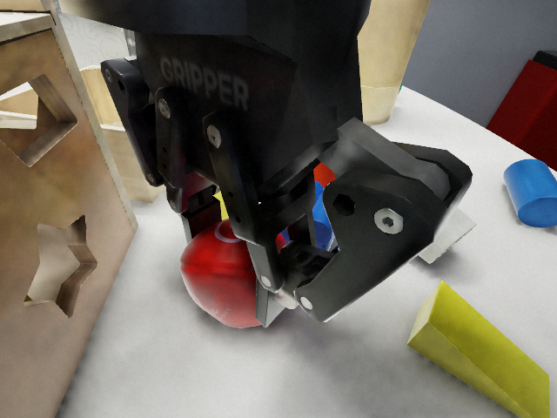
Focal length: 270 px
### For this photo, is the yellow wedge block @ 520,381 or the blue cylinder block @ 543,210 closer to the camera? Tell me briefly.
Going with the yellow wedge block.

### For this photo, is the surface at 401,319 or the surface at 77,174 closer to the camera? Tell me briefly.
Going with the surface at 77,174.

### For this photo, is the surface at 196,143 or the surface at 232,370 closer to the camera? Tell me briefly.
Going with the surface at 196,143.

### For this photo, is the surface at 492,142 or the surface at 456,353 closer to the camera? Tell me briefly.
Going with the surface at 456,353.

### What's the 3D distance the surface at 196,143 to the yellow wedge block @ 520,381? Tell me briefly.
Just about 17.9 cm.

